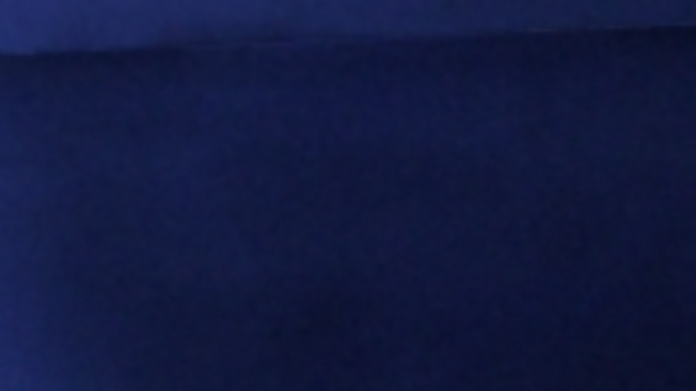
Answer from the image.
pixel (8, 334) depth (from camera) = 0.092 m
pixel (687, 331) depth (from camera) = 0.098 m
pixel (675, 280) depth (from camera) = 0.094 m
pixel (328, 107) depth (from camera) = 0.080 m
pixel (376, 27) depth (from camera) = 0.061 m
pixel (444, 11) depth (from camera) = 0.061 m
